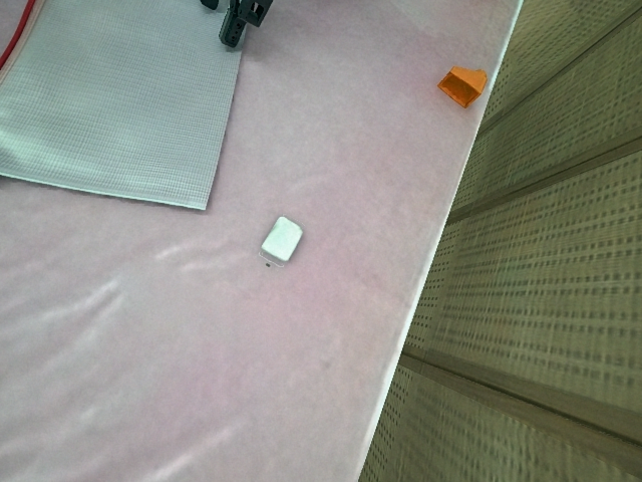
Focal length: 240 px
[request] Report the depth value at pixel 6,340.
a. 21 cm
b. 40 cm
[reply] a
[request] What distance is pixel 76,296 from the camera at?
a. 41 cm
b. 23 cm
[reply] b
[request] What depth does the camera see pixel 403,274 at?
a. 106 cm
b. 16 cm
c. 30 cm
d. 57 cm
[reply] c
